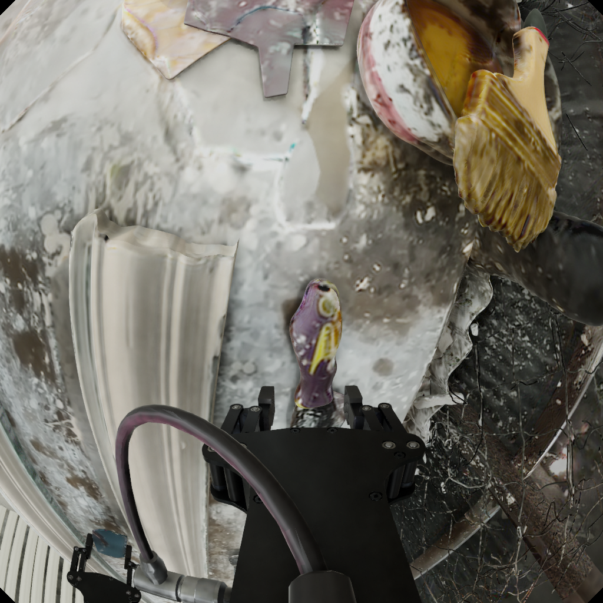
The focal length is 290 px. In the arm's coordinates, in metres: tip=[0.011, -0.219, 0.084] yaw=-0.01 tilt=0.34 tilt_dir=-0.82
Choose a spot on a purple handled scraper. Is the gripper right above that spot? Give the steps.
Purple handled scraper: pixel (319, 398)
Where the gripper would land: (293, 362)
Error right in the picture ≈ 0.014 m
Error up in the picture ≈ -0.020 m
Picture right, in the arm's axes = (cos(yaw), sin(yaw)) = (cos(-0.01), sin(-0.01)) = (1.000, -0.010)
Picture up, in the arm's axes = (-sin(yaw), cos(yaw)) = (0.010, 1.000)
Move = error right × picture right + error up × picture up = 0.014 × (1.000, -0.010) + (-0.020) × (0.010, 1.000) = (0.014, -0.020) m
New position = tip + move = (0.011, -0.219) + (0.014, -0.020) = (0.025, -0.239) m
Distance to move = √(0.014² + (-0.020)²) = 0.024 m
Lined up (within 0.02 m)? 0.024 ≥ 0.02, so no
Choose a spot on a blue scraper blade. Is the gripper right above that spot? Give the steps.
Blue scraper blade: pixel (115, 546)
Where the gripper would land: (293, 362)
Error right in the picture ≈ -0.243 m
Error up in the picture ≈ -0.239 m
Picture right, in the arm's axes = (cos(yaw), sin(yaw)) = (cos(-0.01), sin(-0.01)) = (1.000, -0.010)
Picture up, in the arm's axes = (-sin(yaw), cos(yaw)) = (0.010, 1.000)
Move = error right × picture right + error up × picture up = -0.243 × (1.000, -0.010) + (-0.239) × (0.010, 1.000) = (-0.245, -0.237) m
New position = tip + move = (0.011, -0.219) + (-0.245, -0.237) = (-0.234, -0.456) m
Distance to move = √((-0.245)² + (-0.237)²) = 0.341 m
Lined up (within 0.02 m)? 0.341 ≥ 0.02, so no
